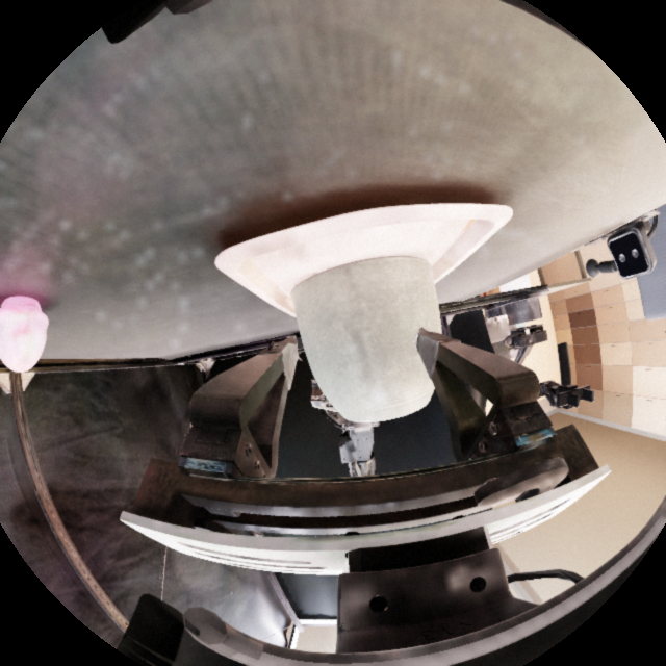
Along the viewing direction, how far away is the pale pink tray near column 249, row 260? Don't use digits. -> Thirteen centimetres
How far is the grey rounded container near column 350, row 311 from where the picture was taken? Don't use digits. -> Seventeen centimetres
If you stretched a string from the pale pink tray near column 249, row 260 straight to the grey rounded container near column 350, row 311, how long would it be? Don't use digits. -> Seven centimetres
